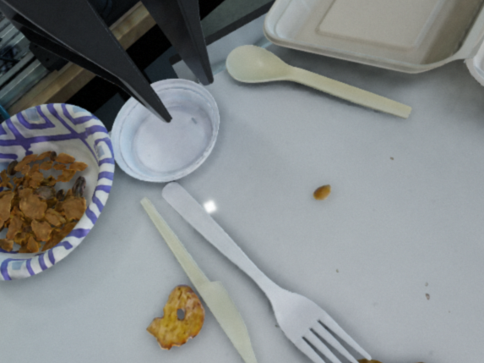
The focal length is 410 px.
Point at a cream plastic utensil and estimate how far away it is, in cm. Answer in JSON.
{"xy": [255, 68], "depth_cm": 34.4}
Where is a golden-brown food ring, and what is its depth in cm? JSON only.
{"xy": [174, 327], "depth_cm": 27.3}
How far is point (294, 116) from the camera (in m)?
0.317
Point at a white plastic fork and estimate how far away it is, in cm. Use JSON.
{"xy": [292, 320], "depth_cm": 25.5}
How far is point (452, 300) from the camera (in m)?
0.235
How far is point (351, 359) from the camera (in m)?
0.222
